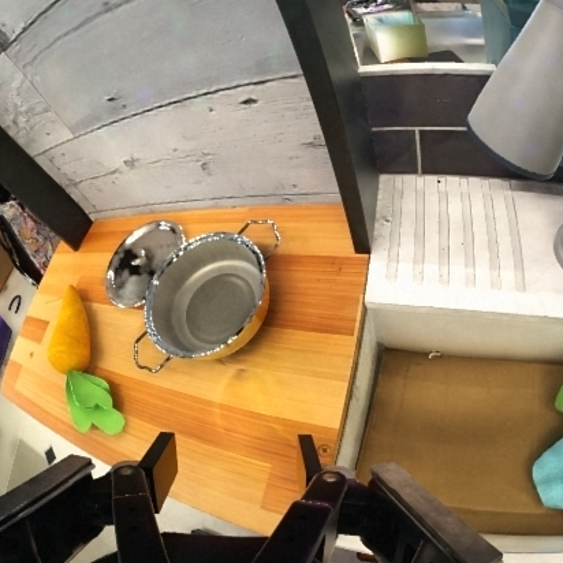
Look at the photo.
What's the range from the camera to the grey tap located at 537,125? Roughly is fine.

8 centimeters

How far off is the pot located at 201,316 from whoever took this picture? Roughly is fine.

27 centimeters

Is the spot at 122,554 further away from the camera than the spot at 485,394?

no

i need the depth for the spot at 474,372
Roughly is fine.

27 centimeters

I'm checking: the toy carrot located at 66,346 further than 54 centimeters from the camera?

no

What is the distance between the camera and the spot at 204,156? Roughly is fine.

27 centimeters

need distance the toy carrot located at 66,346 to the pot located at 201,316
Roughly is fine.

13 centimeters

